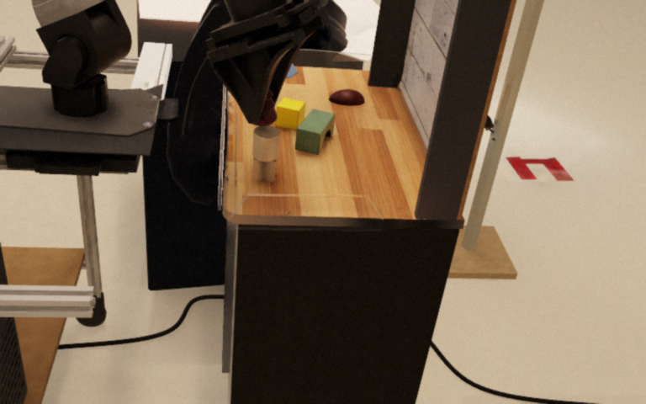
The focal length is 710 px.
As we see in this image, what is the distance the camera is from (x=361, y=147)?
34.19 inches

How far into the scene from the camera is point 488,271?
1548 mm

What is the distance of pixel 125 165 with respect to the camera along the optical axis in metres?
0.80

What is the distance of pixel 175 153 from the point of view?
1.22m

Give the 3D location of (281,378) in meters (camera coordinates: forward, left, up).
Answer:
(0.863, 0.051, -0.215)

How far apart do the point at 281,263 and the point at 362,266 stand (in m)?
0.09

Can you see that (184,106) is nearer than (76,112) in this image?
No

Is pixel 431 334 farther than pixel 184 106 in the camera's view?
No

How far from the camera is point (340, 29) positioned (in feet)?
4.14

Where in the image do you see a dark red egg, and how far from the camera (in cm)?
(353, 96), 96.5 cm

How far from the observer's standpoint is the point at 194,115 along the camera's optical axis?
116.7 cm

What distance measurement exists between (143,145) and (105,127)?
5.4 centimetres

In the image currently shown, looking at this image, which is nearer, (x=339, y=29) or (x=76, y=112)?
(x=76, y=112)

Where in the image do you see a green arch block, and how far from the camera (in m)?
(312, 136), 0.827 m

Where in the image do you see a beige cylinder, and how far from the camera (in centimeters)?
(270,138), 74.5 centimeters

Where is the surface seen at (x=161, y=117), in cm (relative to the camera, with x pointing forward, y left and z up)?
(92.5, 21.2, 11.1)

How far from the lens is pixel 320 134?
0.82 metres

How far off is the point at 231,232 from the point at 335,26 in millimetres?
508

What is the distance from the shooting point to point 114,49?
772 millimetres

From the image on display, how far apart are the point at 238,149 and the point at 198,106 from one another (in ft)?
1.17
